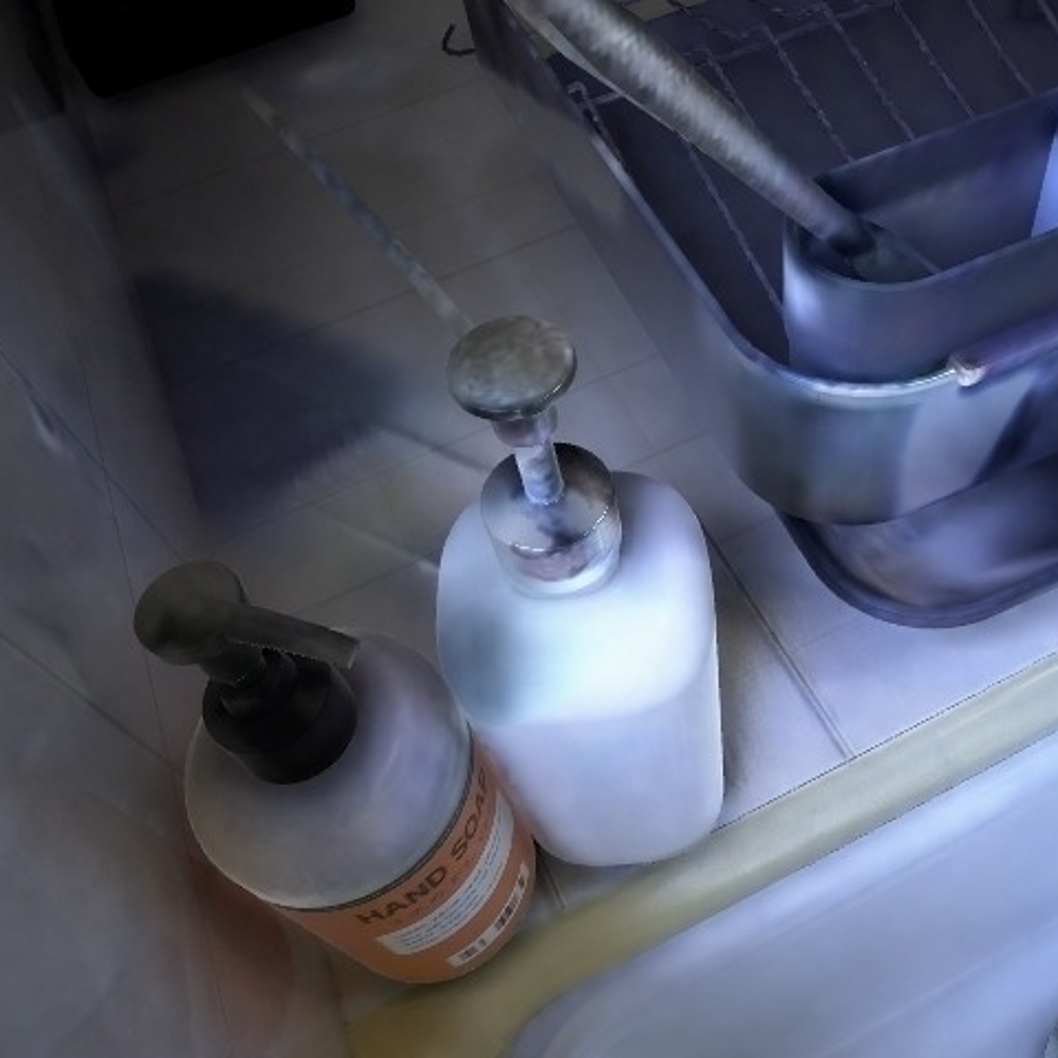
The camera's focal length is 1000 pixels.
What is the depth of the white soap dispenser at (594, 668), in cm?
23.2
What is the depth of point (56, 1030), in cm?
16.2
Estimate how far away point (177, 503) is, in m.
0.40
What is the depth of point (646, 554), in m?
0.23
